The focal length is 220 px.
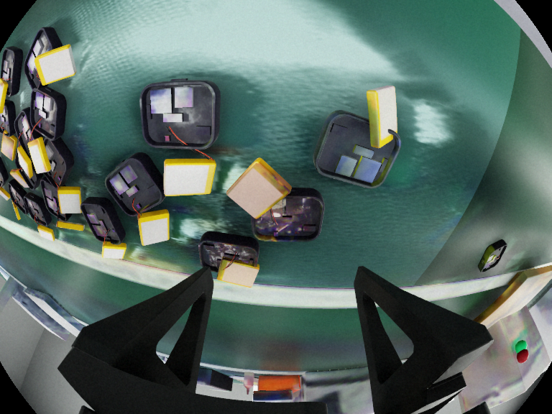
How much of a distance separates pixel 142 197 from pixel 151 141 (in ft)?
0.17

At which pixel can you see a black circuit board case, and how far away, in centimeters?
[233,262], 17.7 centimeters

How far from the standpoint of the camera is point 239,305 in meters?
0.25

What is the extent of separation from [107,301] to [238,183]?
39.2 cm

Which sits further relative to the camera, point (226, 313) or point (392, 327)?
point (392, 327)

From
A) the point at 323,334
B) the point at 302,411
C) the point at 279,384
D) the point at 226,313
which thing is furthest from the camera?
the point at 279,384

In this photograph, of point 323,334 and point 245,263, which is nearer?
point 245,263

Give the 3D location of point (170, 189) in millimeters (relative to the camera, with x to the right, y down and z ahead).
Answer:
(-69, -11, 131)

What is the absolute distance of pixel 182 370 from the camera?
0.07 metres

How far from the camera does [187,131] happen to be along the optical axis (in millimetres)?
119

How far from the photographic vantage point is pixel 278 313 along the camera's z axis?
0.26m

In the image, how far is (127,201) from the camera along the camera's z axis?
150 mm

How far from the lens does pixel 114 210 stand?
162 millimetres

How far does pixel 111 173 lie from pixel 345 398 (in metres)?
0.66

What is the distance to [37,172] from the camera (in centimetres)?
11.8

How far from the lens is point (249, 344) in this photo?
34.1 cm

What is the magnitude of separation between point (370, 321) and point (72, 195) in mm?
260

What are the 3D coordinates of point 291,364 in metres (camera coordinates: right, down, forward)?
(0.037, 0.381, 0.430)
